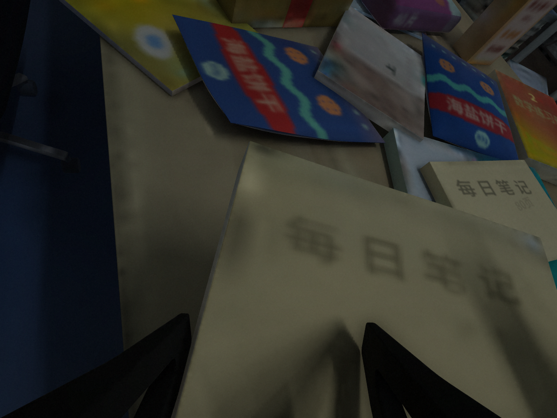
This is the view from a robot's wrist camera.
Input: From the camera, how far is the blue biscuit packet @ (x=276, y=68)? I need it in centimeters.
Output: It's roughly 33 centimeters from the lens.
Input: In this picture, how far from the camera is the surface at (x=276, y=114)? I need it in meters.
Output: Maybe 0.30 meters.
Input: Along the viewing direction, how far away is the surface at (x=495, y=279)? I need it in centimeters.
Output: 15 centimeters.
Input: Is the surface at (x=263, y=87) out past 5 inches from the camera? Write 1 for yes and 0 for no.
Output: 1
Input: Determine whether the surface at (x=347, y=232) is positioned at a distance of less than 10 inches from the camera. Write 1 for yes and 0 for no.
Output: 1
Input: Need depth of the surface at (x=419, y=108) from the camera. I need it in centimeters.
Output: Around 40 centimeters.
